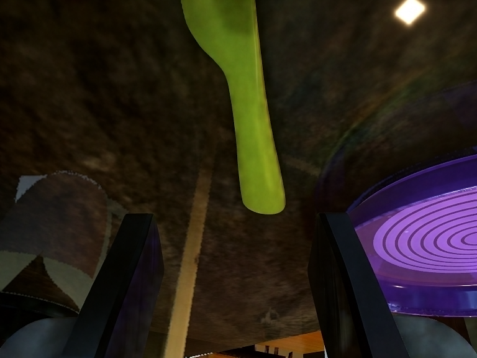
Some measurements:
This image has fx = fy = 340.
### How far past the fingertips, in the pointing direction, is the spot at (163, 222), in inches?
It's 4 inches.

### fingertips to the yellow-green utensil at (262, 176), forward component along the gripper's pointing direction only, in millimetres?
65 millimetres more.

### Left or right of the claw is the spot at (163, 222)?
Left.

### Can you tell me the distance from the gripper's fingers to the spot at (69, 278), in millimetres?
Estimated at 320 millimetres.

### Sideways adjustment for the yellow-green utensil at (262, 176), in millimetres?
My estimate is 11 millimetres to the right.

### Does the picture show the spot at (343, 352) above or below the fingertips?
In the picture, the spot at (343, 352) is below the fingertips.

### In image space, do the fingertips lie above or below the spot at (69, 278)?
In the image, the fingertips are above the spot at (69, 278).

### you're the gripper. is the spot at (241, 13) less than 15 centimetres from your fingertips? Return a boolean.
True

